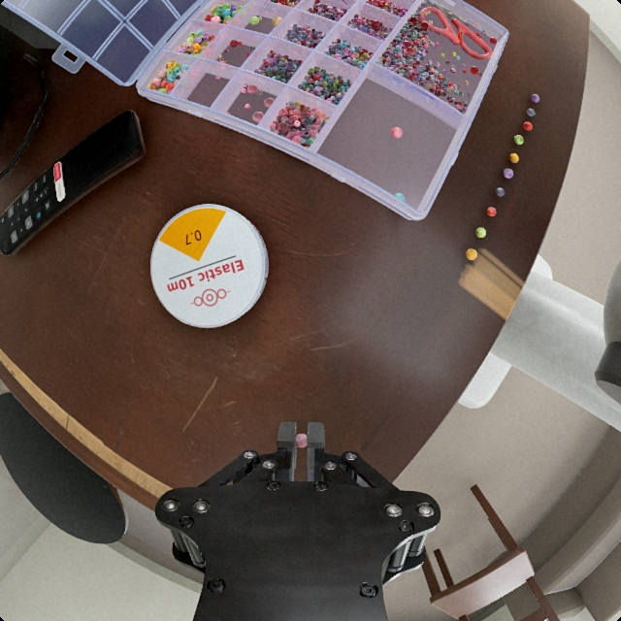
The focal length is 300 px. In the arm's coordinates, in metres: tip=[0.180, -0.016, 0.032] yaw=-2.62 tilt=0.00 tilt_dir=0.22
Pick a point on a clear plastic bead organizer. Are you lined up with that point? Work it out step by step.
Clear plastic bead organizer: at (210, 81)
Going straight down, the gripper lands at: (303, 405)
Offset right in the picture ≈ -0.058 m
Offset up in the picture ≈ 0.205 m
Picture right, in the arm's axes = (cos(yaw), sin(yaw)) = (cos(-2.62), sin(-2.62)) = (-0.867, -0.498)
Picture up, in the arm's axes = (-sin(yaw), cos(yaw)) = (0.498, -0.867)
Move = offset right × picture right + offset up × picture up = -0.058 × (-0.867, -0.498) + 0.205 × (0.498, -0.867) = (0.152, -0.149) m
New position = tip + move = (0.180, -0.016) + (0.152, -0.149) = (0.332, -0.165) m
Distance to move = √(0.152² + (-0.149)²) = 0.213 m
Lined up (within 0.02 m)? 0.213 ≥ 0.02, so no
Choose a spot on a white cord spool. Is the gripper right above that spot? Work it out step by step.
White cord spool: at (222, 260)
Going straight down, the gripper lands at: (303, 405)
Offset right in the picture ≈ -0.041 m
Offset up in the picture ≈ 0.087 m
Picture right, in the arm's axes = (cos(yaw), sin(yaw)) = (cos(-2.62), sin(-2.62)) = (-0.867, -0.498)
Picture up, in the arm's axes = (-sin(yaw), cos(yaw)) = (0.498, -0.867)
Move = offset right × picture right + offset up × picture up = -0.041 × (-0.867, -0.498) + 0.087 × (0.498, -0.867) = (0.079, -0.055) m
New position = tip + move = (0.180, -0.016) + (0.079, -0.055) = (0.259, -0.071) m
Distance to move = √(0.079² + (-0.055)²) = 0.096 m
Lined up (within 0.02 m)? 0.096 ≥ 0.02, so no
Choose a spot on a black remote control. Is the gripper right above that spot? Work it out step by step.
Black remote control: at (50, 199)
Going straight down, the gripper lands at: (303, 405)
Offset right in the picture ≈ -0.174 m
Offset up in the picture ≈ 0.138 m
Picture right, in the arm's axes = (cos(yaw), sin(yaw)) = (cos(-2.62), sin(-2.62)) = (-0.867, -0.498)
Picture up, in the arm's axes = (-sin(yaw), cos(yaw)) = (0.498, -0.867)
Move = offset right × picture right + offset up × picture up = -0.174 × (-0.867, -0.498) + 0.138 × (0.498, -0.867) = (0.220, -0.033) m
New position = tip + move = (0.180, -0.016) + (0.220, -0.033) = (0.400, -0.049) m
Distance to move = √(0.220² + (-0.033)²) = 0.222 m
Lined up (within 0.02 m)? 0.222 ≥ 0.02, so no
